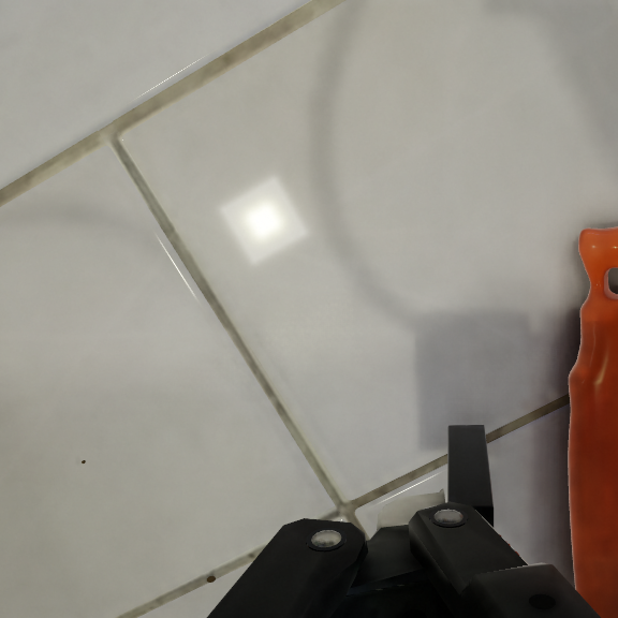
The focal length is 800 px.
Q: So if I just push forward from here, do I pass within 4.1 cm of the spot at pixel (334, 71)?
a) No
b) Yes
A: a
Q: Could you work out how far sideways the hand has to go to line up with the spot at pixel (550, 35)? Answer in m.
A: left 0.014 m
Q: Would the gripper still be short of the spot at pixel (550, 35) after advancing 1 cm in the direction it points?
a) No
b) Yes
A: b
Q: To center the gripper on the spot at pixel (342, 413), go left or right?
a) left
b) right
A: a
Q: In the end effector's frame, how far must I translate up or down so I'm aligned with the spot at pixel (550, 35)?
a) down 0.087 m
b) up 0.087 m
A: b
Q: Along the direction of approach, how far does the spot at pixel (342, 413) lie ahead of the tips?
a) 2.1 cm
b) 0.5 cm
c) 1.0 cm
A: a
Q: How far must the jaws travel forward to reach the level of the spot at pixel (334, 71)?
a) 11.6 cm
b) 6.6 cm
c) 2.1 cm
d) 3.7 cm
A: c
